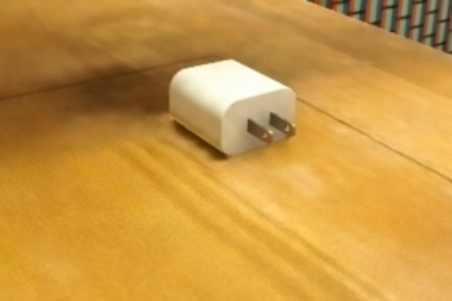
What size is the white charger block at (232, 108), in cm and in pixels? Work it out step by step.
Actual size ≈ 5.9 cm
Endpoints: (172, 78), (286, 135)
Size in pixels = √((286 - 172)² + (135 - 78)²) = 127 px
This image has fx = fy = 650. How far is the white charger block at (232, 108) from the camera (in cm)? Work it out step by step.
Distance = focal length × actual size / size in pixels = 650 × 5.9 / 127 = 30.2 cm
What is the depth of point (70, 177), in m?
0.258
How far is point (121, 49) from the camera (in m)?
0.398
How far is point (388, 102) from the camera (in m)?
0.355
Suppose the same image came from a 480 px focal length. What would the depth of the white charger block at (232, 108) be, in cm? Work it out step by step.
Distance = focal length × actual size / size in pixels = 480 × 5.9 / 127 = 22.3 cm
